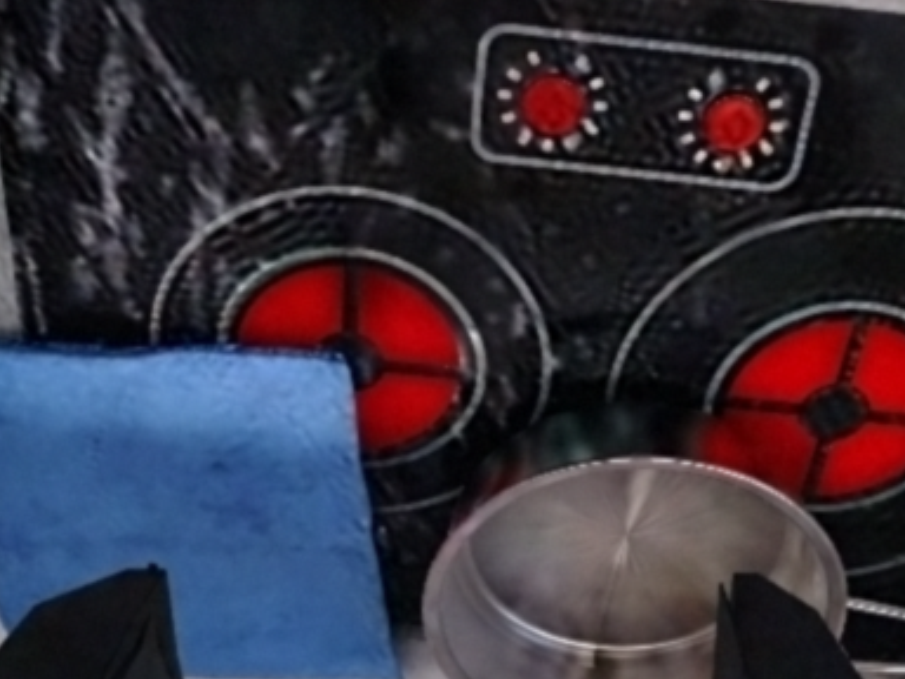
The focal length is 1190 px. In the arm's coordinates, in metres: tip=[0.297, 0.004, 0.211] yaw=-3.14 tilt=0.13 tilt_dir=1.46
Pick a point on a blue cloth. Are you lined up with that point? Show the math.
Blue cloth: pixel (218, 437)
Where the gripper would land: (494, 120)
Error right in the picture ~ -0.065 m
Error up in the picture ~ -0.078 m
Picture right, in the arm's axes = (cos(yaw), sin(yaw)) = (cos(-3.14), sin(-3.14)) = (-1.000, -0.002)
Picture up, in the arm's axes = (-sin(yaw), cos(yaw)) = (0.002, -1.000)
Move = error right * picture right + error up * picture up = -0.065 * (-1.000, -0.002) + (-0.078) * (0.002, -1.000) = (0.065, 0.078) m
Target = tip + move = (0.297, 0.004) + (0.065, 0.078) = (0.362, 0.082) m
Distance to move = sqrt(0.065**2 + 0.078**2) = 0.102 m
Lined up (within 0.02 m)? 0.102 >= 0.02, so no
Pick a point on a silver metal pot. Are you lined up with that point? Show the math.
Silver metal pot: pixel (576, 644)
Where the gripper would land: (494, 120)
Error right in the picture ~ 0.020 m
Error up in the picture ~ -0.151 m
Picture right, in the arm's axes = (cos(yaw), sin(yaw)) = (cos(-3.14), sin(-3.14)) = (-1.000, -0.002)
Picture up, in the arm's axes = (-sin(yaw), cos(yaw)) = (0.002, -1.000)
Move = error right * picture right + error up * picture up = 0.020 * (-1.000, -0.002) + (-0.151) * (0.002, -1.000) = (-0.020, 0.151) m
Target = tip + move = (0.297, 0.004) + (-0.020, 0.151) = (0.277, 0.155) m
Distance to move = sqrt((-0.020)**2 + 0.151**2) = 0.152 m
Lined up (within 0.02 m)? 0.152 >= 0.02, so no
